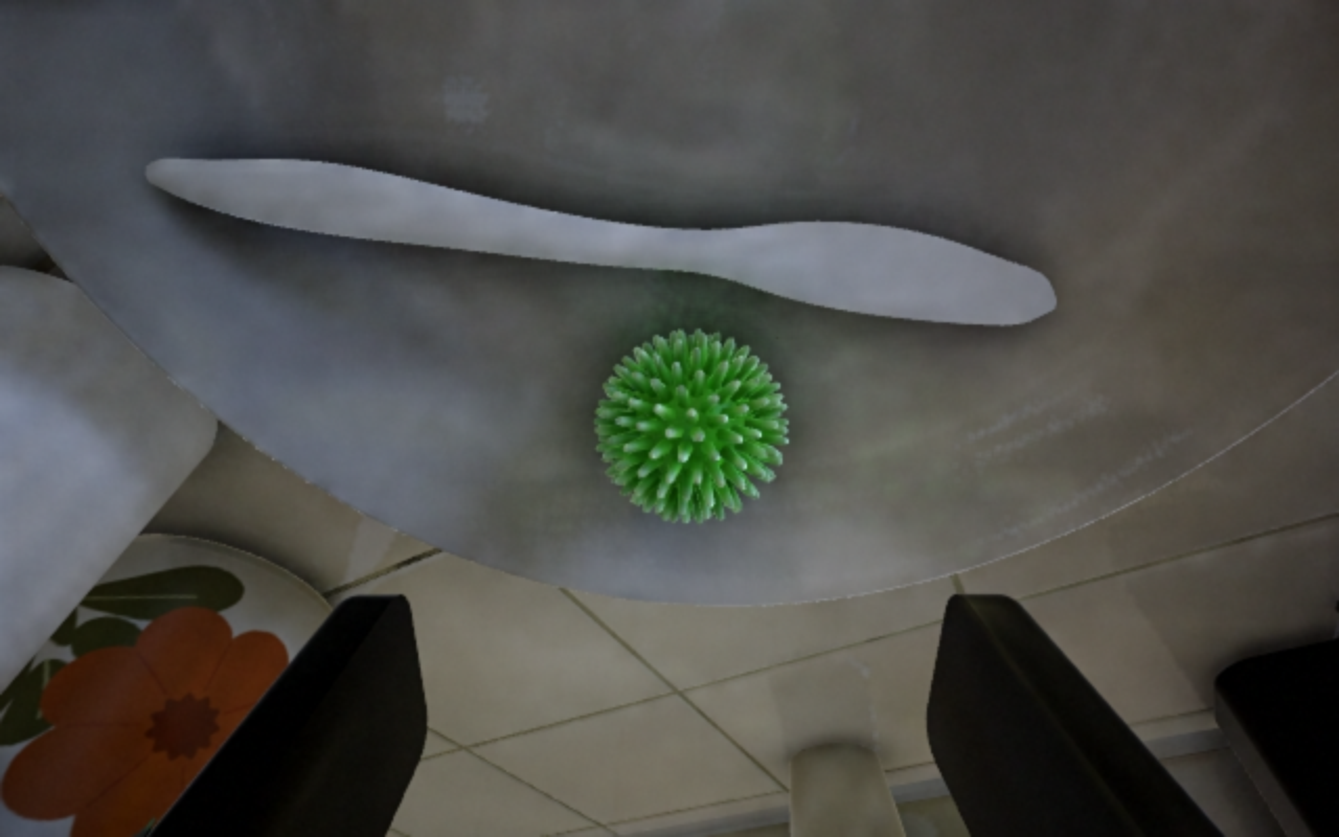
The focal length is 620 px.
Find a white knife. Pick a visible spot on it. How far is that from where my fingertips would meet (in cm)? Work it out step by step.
Where the fingertips would meet: pixel (673, 634), depth ≈ 7.7 cm
White knife: pixel (432, 212), depth ≈ 9.8 cm
Ahead = object depth − fingertip depth = 9.8 − 7.7 = 2.1 cm
Right of the fingertips ≈ -3.8 cm
Down from the fingertips ≈ -6.0 cm
Total distance = √(ahead² + right² + down²) = √(2.1² + (-3.8)² + (-6.0)²) = 7.4 cm
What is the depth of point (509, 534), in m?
0.141
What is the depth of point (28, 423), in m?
0.112
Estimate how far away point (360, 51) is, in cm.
9.7
